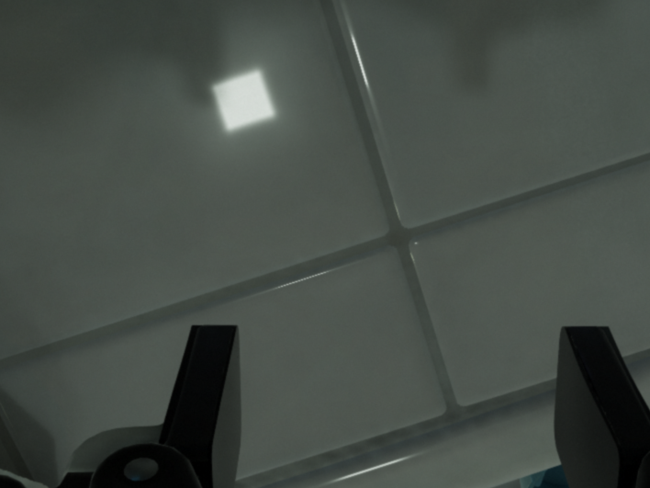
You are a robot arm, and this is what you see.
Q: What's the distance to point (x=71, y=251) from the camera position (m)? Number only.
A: 0.261
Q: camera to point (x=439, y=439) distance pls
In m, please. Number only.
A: 0.293
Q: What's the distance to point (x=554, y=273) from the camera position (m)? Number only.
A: 0.276
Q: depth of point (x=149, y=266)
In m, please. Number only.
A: 0.265
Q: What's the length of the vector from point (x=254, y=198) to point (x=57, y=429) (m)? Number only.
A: 0.081
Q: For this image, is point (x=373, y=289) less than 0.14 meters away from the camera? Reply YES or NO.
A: NO
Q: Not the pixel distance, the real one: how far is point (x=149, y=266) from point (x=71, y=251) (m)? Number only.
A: 0.019
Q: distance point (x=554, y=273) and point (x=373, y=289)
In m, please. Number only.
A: 0.046
